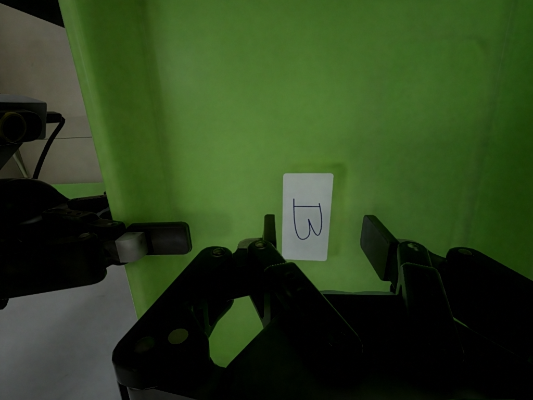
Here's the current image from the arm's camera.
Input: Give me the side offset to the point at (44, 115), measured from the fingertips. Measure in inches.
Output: 9.6 inches to the left
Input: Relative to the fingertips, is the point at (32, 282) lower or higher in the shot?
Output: Lower
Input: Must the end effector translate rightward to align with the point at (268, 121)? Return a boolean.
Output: False
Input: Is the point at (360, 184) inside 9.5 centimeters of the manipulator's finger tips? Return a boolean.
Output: True
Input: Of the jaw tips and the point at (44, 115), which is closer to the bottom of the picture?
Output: The jaw tips
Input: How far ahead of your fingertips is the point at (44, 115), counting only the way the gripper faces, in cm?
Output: Roughly 11.0 centimeters
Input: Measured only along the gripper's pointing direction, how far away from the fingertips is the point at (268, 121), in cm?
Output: Roughly 4.7 centimeters
